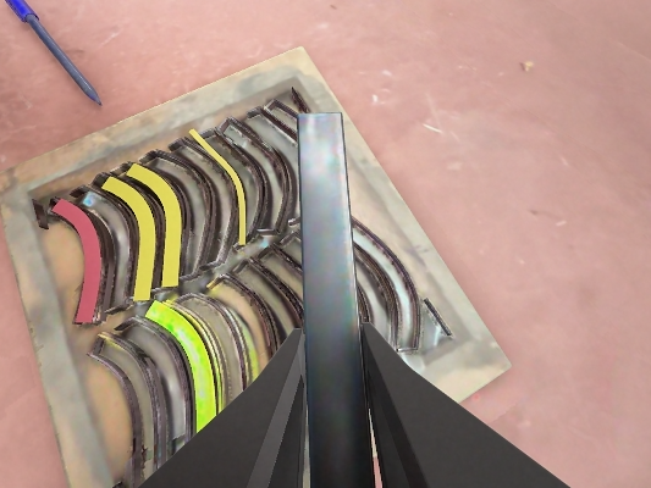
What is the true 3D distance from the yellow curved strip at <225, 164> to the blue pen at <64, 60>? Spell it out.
one hundred sixty-nine millimetres
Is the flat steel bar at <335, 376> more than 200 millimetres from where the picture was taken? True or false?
false
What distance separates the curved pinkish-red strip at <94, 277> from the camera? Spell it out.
one hundred ninety-six millimetres
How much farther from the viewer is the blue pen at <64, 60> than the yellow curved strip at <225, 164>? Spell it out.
fifty millimetres
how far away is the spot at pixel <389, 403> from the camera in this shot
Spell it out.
sixty-eight millimetres
